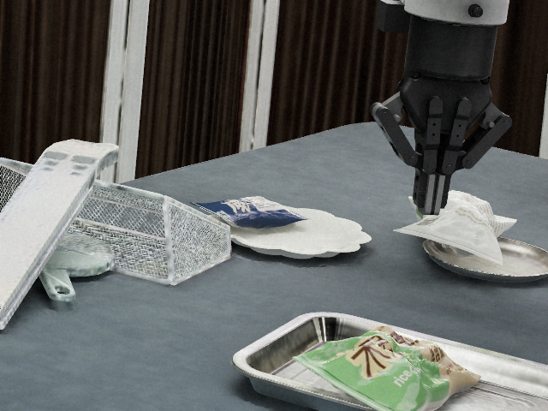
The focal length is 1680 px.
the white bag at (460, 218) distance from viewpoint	1.57 meters
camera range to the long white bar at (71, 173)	1.48 meters
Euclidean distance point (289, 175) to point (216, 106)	0.34 meters
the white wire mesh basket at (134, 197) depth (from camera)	1.53 meters
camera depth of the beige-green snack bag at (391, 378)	1.19 meters
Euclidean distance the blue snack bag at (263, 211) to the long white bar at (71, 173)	0.25 meters
